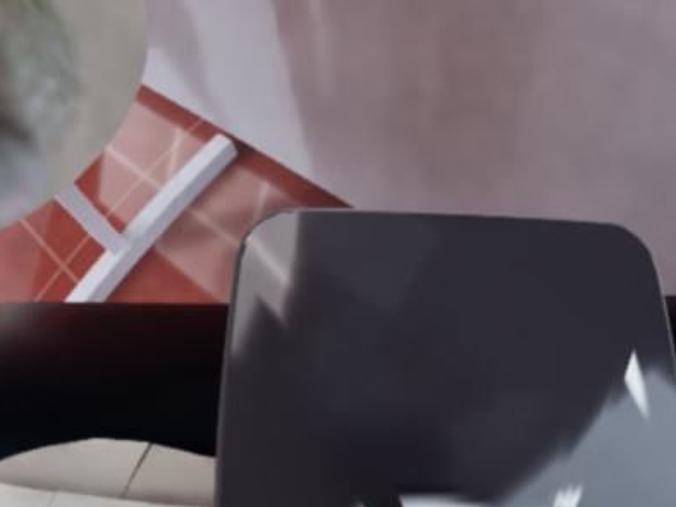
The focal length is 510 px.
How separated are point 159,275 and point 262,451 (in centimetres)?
57.8

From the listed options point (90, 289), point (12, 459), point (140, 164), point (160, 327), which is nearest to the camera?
point (12, 459)

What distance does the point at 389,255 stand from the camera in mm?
78

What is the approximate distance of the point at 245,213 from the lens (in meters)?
0.629

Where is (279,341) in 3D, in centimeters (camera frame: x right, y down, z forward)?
(-0.9, 1.2, 7.3)

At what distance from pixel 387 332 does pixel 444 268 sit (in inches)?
0.53

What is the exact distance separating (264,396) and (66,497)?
0.216 feet

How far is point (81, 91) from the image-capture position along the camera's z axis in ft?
0.491

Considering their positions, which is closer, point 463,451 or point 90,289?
point 463,451

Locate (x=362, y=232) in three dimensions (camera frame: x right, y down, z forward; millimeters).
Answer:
(4, -3, 80)

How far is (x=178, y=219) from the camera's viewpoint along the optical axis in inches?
25.16

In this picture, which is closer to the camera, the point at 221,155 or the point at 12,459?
the point at 12,459

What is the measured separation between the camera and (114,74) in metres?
0.161

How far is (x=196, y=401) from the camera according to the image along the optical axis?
6.43 inches

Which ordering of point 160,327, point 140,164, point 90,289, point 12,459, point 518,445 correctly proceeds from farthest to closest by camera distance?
1. point 140,164
2. point 90,289
3. point 160,327
4. point 12,459
5. point 518,445

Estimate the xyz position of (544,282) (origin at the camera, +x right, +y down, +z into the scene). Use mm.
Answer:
(32, 4, 75)

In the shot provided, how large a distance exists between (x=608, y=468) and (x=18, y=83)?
16.8 cm

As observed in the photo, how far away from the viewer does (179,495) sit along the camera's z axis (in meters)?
0.119

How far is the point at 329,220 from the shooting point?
82 mm

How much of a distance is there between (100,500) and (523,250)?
100 millimetres

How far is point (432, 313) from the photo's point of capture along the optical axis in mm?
73

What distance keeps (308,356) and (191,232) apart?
585 millimetres

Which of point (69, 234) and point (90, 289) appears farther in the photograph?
point (69, 234)
